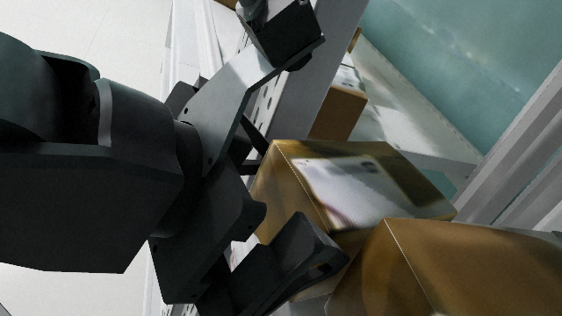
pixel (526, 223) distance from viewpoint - 19.5 in.
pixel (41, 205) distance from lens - 4.7 in.
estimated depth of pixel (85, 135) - 5.6 in.
